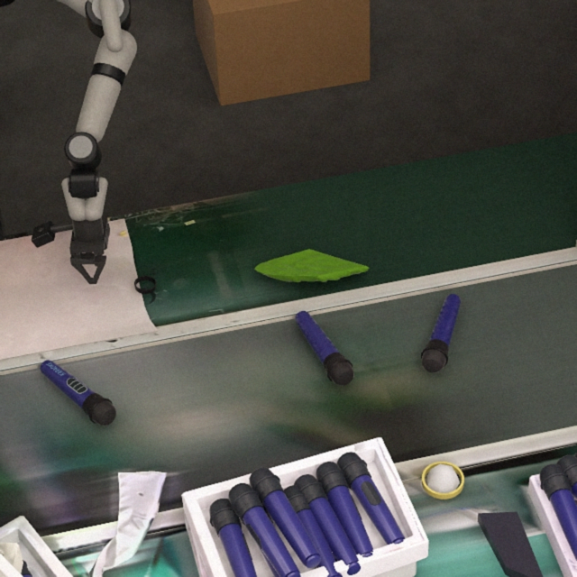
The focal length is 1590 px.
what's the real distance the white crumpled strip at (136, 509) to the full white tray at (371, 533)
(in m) 0.42 m.
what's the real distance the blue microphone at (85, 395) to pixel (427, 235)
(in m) 0.80 m.
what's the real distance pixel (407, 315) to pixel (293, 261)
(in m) 0.26 m.
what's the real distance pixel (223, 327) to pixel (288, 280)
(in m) 0.17 m.
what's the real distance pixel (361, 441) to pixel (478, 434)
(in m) 0.21 m.
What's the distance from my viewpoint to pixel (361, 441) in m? 2.88 m.
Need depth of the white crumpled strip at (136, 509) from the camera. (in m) 2.77 m.
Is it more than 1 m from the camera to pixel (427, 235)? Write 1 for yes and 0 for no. 1
